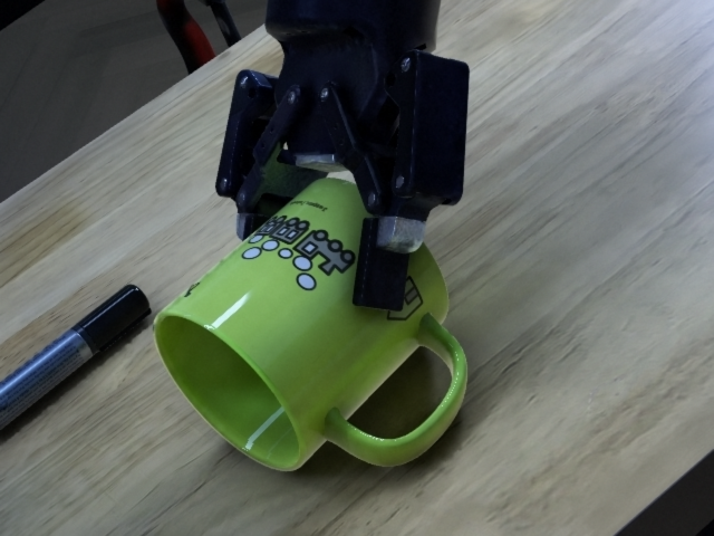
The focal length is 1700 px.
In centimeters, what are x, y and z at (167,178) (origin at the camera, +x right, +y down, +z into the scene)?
(-10.7, -5.1, 96.1)

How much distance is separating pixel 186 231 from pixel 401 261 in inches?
9.41

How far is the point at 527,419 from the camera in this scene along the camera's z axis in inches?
27.18

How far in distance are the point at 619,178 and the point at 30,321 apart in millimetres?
317

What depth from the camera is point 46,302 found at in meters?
0.902

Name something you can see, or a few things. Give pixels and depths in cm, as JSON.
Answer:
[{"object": "lime green mug", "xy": [262, 363], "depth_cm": 66.6}, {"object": "marker", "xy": [35, 375], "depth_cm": 82.0}]

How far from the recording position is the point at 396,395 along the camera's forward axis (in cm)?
73.3

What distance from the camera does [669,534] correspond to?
64.0 centimetres

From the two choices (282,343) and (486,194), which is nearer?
(282,343)

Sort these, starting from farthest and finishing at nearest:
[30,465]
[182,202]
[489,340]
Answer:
[182,202] → [30,465] → [489,340]

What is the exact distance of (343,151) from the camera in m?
0.697

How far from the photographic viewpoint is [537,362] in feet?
2.350

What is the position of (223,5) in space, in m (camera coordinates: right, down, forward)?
(-0.093, -0.184, 1.192)

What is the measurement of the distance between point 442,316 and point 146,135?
34.0cm

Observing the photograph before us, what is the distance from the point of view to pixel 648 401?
673 mm

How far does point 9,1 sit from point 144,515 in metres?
0.492

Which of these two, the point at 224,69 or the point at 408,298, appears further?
the point at 224,69

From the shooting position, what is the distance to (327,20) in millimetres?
701
